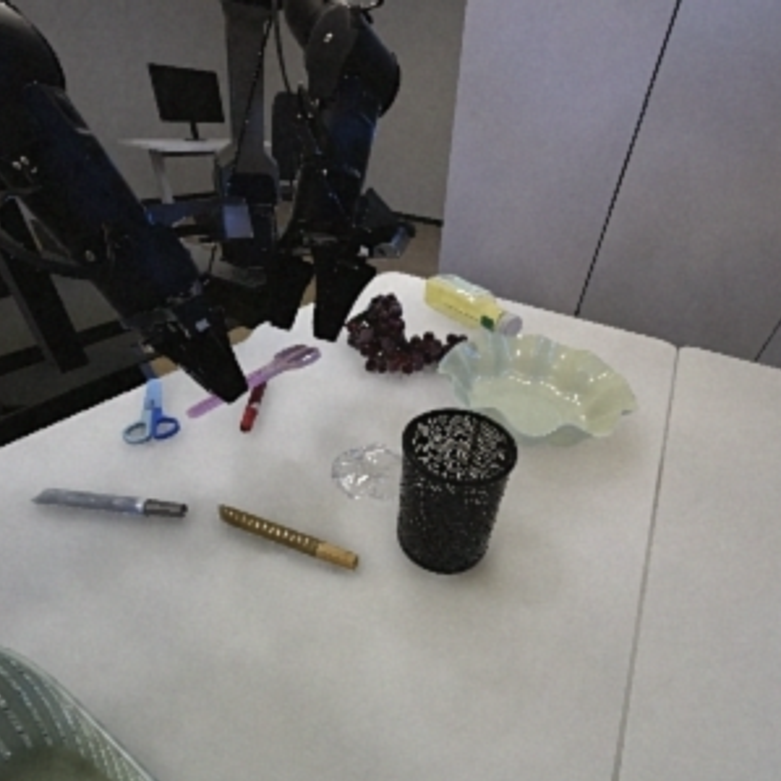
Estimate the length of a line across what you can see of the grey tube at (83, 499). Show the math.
True size ~ 9.4 cm
Opposite edges: (37, 494), (143, 506)
Apparent size = sqrt((143 - 37)**2 + (506 - 494)**2) = 107 px
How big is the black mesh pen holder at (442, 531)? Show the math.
True size ~ 12.9 cm
Opposite edges: (451, 574), (462, 410)
Apparent size = sqrt((462 - 451)**2 + (574 - 410)**2) = 164 px
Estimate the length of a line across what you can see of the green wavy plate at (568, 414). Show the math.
True size ~ 20.6 cm
Opposite edges: (451, 385), (634, 396)
Apparent size = sqrt((634 - 451)**2 + (396 - 385)**2) = 183 px
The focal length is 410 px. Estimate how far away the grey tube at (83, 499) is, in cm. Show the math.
Depth = focal length * true size / apparent size = 410 * 9.4 / 107 = 36.0 cm
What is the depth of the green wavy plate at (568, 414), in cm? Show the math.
Depth = focal length * true size / apparent size = 410 * 20.6 / 183 = 46.2 cm
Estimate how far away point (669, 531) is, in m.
0.372
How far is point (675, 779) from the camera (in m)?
0.230
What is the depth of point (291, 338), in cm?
63.7
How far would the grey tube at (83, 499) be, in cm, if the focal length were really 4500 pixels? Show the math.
Depth = focal length * true size / apparent size = 4500 * 9.4 / 107 = 395.3 cm
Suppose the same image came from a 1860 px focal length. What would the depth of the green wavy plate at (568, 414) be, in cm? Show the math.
Depth = focal length * true size / apparent size = 1860 * 20.6 / 183 = 209.4 cm
